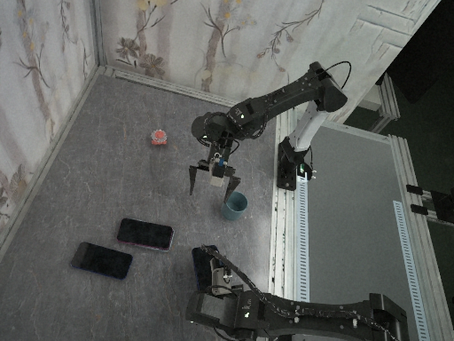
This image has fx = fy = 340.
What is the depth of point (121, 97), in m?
1.247
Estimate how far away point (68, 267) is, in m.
0.886
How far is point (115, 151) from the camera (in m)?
1.114
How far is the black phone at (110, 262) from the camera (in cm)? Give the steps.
Actual size ≈ 14.7 cm
Endpoints: (75, 253), (129, 268)
Size in the image = √((129 − 75)² + (268 − 253)²) = 56 px
Depth = focal length × actual size ÷ size in the image = 340 × 14.7 ÷ 56 = 89.2 cm
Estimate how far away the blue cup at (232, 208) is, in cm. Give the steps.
Actual size ≈ 9.4 cm
Endpoints: (224, 218), (244, 195)
Size in the image = √((244 − 224)² + (218 − 195)²) = 30 px
Depth = focal length × actual size ÷ size in the image = 340 × 9.4 ÷ 30 = 106.5 cm
